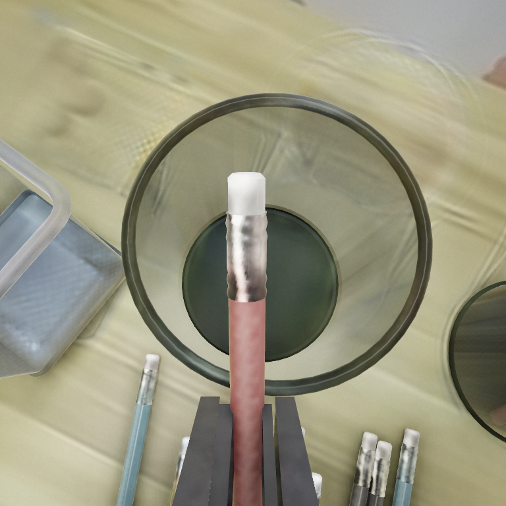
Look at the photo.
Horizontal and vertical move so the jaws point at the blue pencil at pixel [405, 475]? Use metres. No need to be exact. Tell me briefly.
Just 0.07 m right and 0.10 m down.
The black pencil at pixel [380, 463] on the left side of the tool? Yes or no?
No
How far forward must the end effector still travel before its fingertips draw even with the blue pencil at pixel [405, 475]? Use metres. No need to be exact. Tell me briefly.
I'd say 0.07 m.
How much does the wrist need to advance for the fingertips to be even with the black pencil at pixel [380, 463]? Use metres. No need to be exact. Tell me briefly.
About 0.08 m, forward only.
